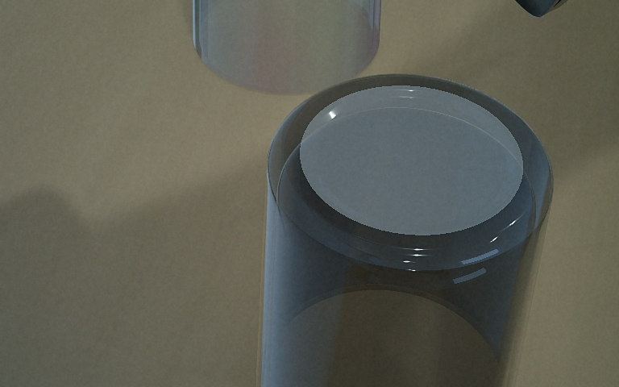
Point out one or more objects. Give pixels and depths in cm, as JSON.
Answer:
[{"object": "translucent cup", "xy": [419, 226], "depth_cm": 25.8}]

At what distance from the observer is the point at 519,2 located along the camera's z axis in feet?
0.561

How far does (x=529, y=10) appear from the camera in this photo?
0.170 meters

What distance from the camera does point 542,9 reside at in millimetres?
166

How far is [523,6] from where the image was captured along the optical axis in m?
0.171

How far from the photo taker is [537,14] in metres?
0.168

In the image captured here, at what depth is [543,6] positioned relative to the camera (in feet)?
0.543

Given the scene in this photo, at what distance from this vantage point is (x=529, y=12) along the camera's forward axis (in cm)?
17.0
